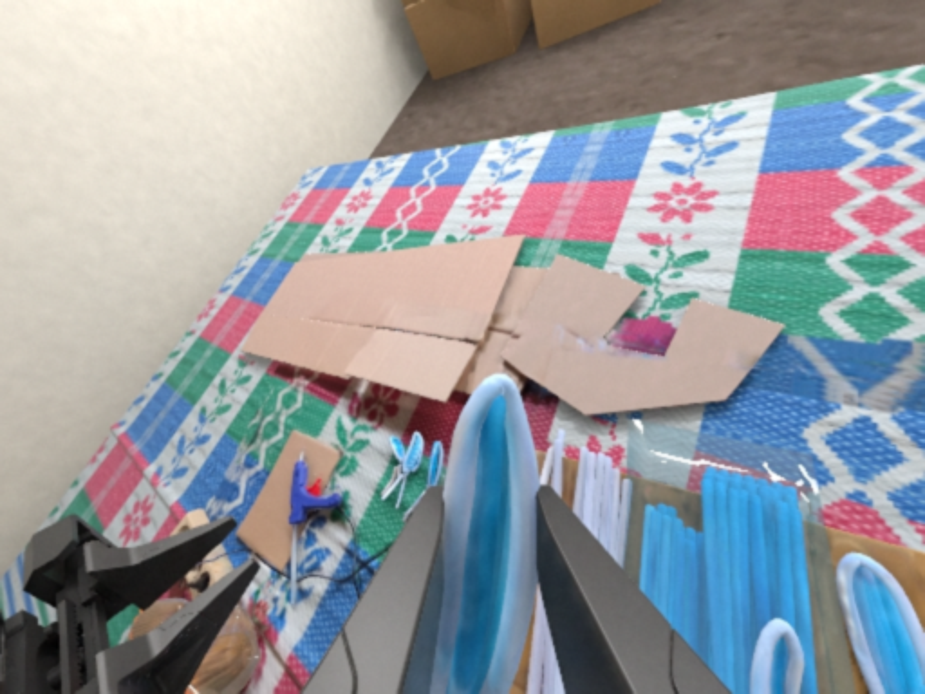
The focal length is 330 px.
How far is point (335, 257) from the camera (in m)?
1.024
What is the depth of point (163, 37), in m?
1.052
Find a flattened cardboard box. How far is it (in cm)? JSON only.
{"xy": [315, 329], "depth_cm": 87.3}
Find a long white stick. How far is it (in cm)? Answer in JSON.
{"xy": [589, 517], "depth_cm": 23.0}
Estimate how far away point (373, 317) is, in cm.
80.7
